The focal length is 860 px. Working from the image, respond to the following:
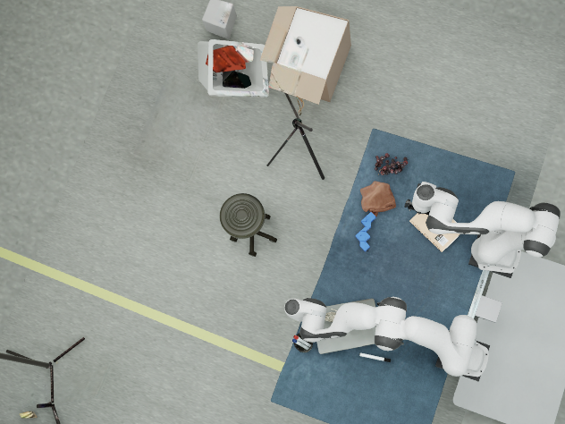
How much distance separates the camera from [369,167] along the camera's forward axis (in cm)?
418.1

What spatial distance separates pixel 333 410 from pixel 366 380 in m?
0.202

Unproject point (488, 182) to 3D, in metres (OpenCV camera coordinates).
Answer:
(0.985, -0.139, 4.093)

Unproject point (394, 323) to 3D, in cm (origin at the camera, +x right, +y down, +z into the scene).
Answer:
(45.1, 44.7, 344.1)

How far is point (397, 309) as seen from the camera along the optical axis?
3.458m

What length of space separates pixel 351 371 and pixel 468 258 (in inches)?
29.92

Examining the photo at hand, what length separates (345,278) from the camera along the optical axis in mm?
4059

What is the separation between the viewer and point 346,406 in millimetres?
3911

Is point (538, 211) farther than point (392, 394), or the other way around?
point (392, 394)

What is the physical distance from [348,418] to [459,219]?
1064 millimetres

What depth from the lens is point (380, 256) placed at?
406.6 centimetres

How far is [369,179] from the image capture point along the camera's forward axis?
164.04 inches

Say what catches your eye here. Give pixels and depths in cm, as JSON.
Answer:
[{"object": "carton", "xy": [304, 68], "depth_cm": 478.5}, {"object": "basket", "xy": [245, 69], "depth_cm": 514.2}, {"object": "tripod", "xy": [298, 121], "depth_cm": 449.3}, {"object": "brown cloth", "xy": [374, 198], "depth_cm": 411.7}, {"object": "light grey block", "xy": [223, 29], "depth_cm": 512.3}, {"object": "stool", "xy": [249, 217], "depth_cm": 447.6}]

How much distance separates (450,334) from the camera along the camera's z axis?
356.5 centimetres

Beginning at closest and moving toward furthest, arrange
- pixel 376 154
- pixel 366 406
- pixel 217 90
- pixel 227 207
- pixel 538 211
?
pixel 538 211
pixel 366 406
pixel 376 154
pixel 227 207
pixel 217 90

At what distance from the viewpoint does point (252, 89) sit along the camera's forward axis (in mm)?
4920

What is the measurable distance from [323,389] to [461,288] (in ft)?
2.609

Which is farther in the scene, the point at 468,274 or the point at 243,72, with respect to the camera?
the point at 243,72
